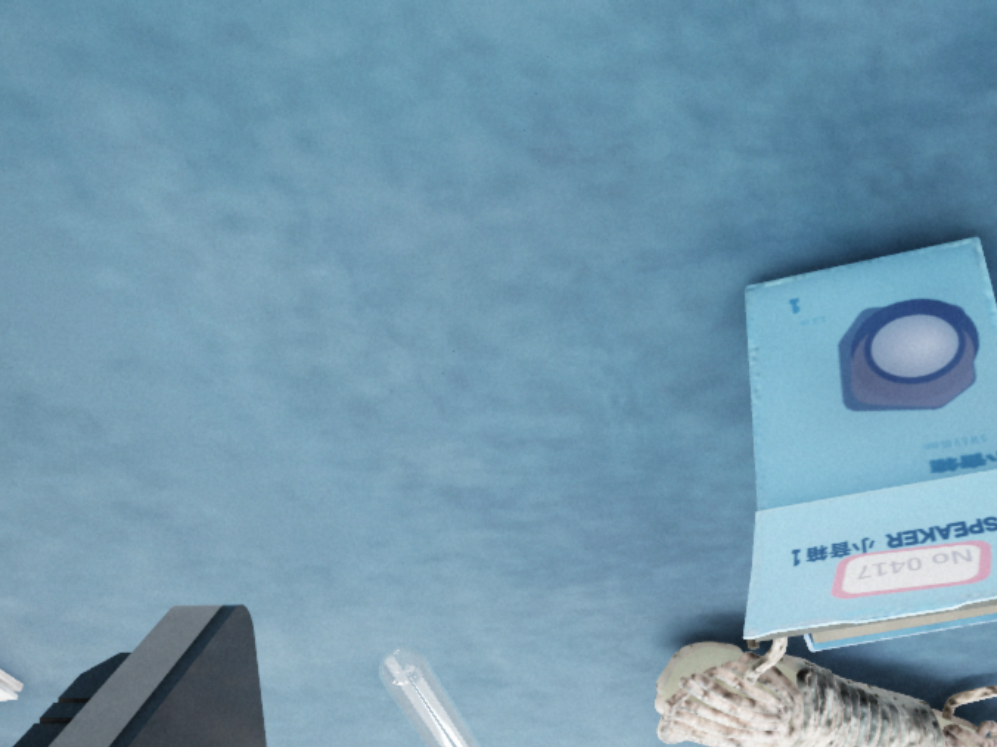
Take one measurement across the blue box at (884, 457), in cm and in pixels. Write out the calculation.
Real size ≈ 10.7 cm
Edge pixels: (843, 265), (922, 633)
Size in pixels = √((922 - 843)² + (633 - 265)²) = 376 px
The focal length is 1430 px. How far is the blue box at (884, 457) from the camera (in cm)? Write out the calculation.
Depth = focal length × real size / size in pixels = 1430 × 10.7 / 376 = 40.7 cm
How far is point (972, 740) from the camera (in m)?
0.598
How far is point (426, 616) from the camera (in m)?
0.564
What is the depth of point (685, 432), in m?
0.471
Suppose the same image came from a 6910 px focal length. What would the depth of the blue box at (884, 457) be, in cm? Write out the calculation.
Depth = focal length × real size / size in pixels = 6910 × 10.7 / 376 = 196.6 cm
